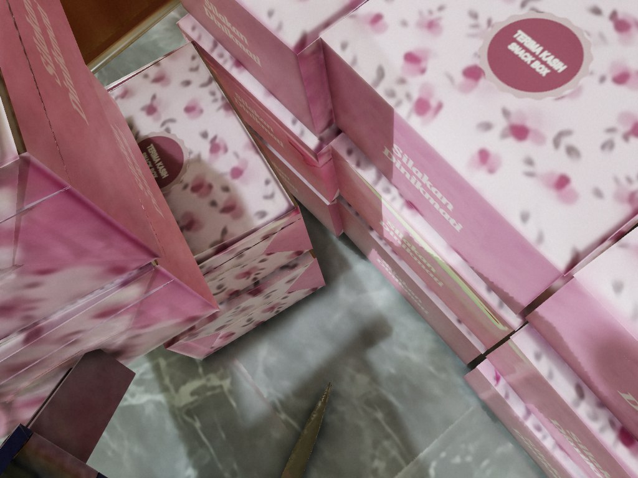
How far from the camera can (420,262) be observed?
0.971 ft

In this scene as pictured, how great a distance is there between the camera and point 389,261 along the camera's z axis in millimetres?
343

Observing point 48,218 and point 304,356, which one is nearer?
point 48,218

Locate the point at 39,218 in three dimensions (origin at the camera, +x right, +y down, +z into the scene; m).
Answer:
(-0.070, -0.005, 0.125)

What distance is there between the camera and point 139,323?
206 millimetres

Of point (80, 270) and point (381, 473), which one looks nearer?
point (80, 270)

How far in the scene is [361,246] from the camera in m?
0.392

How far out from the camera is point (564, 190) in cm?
18.2

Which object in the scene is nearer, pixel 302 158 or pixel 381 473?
pixel 302 158

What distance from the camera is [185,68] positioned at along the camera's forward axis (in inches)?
12.50

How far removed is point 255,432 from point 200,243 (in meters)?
0.174

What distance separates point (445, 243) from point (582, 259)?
3.42 inches

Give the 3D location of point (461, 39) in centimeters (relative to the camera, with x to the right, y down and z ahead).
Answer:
(6.0, -8.3, 21.0)

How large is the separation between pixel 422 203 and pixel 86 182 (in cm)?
16.0

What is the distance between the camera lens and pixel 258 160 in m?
0.287

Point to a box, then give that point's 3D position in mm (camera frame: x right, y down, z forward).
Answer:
[245,312], at (-52, 52, 358)

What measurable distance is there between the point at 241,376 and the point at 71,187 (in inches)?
11.60

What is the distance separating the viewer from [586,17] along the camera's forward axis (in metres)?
0.206
